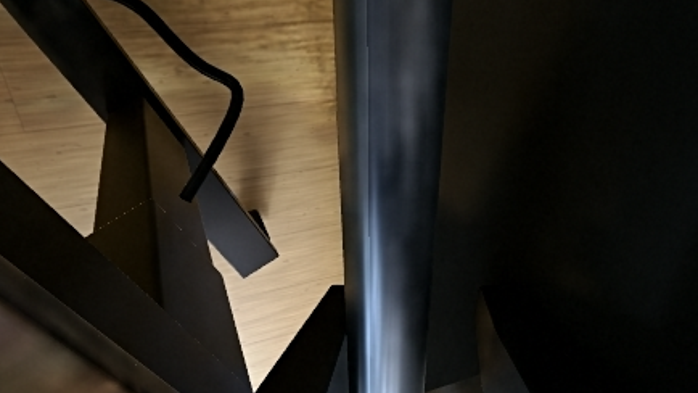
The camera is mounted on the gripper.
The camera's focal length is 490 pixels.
Q: After going 10 mm forward, am I still short of the spot at (x=79, y=374)? Return a boolean.
A: True
Q: quick check: the spot at (x=79, y=374) left or right of the tool tip
A: Left
